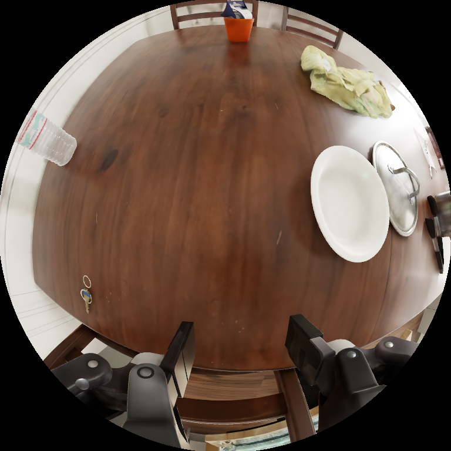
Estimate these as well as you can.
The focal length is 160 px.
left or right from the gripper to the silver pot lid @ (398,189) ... Right
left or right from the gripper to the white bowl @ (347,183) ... Right
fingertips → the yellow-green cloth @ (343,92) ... 39cm
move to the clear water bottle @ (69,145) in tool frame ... Left 30cm, up 22cm, forward 6cm
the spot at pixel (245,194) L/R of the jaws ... Right
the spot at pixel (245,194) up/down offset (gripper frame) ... Up 10cm
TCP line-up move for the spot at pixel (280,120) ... Right 7cm, up 22cm
